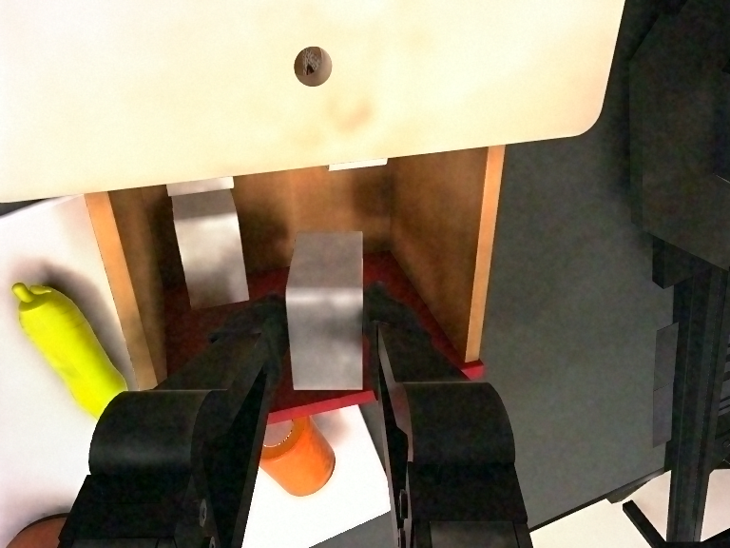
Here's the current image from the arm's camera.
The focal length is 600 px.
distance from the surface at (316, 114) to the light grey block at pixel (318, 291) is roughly five centimetres
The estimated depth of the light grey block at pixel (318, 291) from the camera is sixteen centimetres.
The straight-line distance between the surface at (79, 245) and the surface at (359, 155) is fifteen centimetres.
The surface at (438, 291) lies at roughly twenty-two centimetres from the camera.
